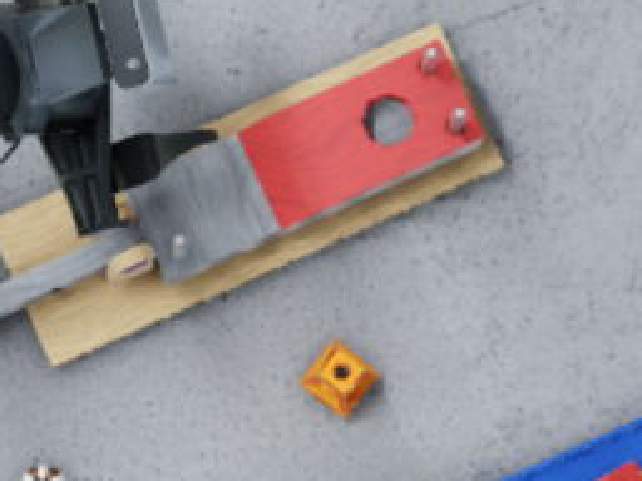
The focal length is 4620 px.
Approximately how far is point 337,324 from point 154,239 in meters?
0.110

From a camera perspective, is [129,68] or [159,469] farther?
[159,469]

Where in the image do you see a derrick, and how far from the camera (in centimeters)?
(342, 394), 238.5 centimeters

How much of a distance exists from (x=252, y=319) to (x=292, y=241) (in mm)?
46

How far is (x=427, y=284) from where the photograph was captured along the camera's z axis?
2.430 meters

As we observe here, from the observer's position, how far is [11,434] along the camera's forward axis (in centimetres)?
241.2

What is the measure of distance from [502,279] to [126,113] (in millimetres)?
216

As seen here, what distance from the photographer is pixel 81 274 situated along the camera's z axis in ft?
7.853

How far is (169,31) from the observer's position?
8.014 feet

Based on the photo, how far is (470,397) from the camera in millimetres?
2423

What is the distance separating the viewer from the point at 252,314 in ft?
7.955

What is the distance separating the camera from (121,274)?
238.3cm

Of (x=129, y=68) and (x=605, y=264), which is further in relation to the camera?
(x=605, y=264)

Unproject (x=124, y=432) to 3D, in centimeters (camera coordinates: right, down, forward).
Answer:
(-10.3, 10.0, 241.4)

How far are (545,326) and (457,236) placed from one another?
0.066 m

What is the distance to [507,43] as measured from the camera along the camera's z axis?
2.448m

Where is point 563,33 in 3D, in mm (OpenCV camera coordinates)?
(128, -109, 2450)
